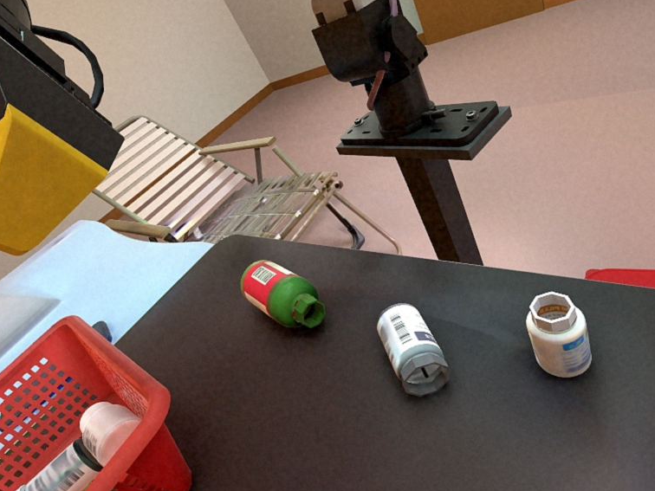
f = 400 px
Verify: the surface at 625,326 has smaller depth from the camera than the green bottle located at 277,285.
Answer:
Yes
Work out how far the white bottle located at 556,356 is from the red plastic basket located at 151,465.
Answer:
Approximately 22.1 centimetres
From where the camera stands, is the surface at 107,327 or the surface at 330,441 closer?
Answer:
The surface at 330,441
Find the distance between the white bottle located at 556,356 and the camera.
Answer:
Approximately 19.4 centimetres
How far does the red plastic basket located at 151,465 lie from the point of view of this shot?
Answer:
Approximately 22.1 centimetres
